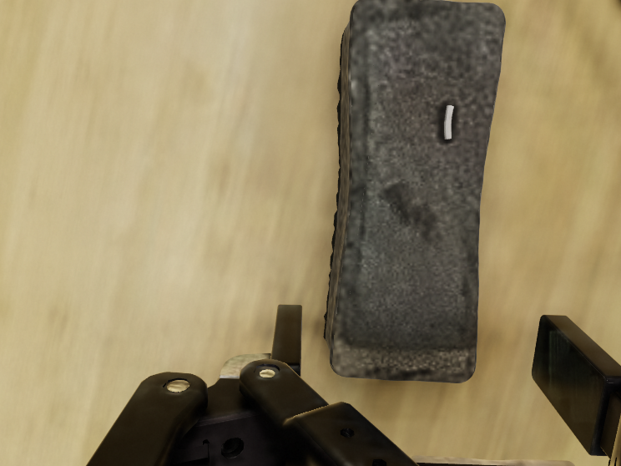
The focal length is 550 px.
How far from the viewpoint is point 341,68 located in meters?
0.195

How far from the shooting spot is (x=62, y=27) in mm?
201

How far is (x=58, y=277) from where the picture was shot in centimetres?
21.1

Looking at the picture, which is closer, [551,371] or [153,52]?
[551,371]

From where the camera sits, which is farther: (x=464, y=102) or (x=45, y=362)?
(x=45, y=362)

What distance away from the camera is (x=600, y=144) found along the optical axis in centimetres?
20.4

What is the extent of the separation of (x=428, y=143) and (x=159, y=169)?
100mm

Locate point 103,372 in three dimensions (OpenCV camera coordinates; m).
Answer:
(-0.082, 0.055, 0.214)

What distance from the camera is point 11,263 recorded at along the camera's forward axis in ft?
0.689

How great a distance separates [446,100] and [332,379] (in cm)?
11.3

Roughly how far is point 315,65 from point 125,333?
0.413 feet

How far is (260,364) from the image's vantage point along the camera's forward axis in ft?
0.394

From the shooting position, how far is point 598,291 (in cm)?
21.0

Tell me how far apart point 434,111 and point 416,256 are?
0.047 metres

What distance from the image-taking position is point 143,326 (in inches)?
8.36

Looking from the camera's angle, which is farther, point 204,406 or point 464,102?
point 464,102

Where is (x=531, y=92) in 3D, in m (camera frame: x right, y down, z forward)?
(0.082, -0.052, 0.202)
